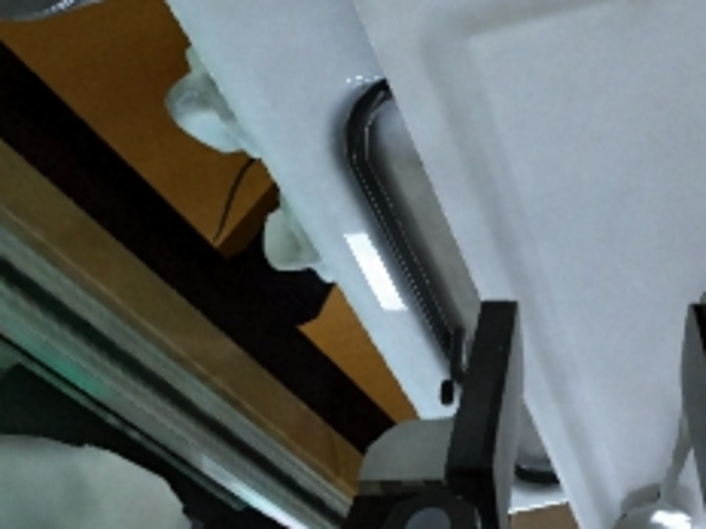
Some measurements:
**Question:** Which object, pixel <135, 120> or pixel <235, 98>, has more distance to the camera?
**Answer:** Pixel <135, 120>

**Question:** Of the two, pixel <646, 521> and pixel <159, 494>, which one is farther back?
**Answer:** Pixel <159, 494>

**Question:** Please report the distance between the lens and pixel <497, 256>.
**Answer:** About 18.1 cm

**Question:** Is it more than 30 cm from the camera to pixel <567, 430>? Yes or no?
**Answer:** No

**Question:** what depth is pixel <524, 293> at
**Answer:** About 18.8 cm

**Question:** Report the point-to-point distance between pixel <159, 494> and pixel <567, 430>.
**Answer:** About 26.3 cm

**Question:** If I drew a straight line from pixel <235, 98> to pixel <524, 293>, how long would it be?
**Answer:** About 11.7 cm

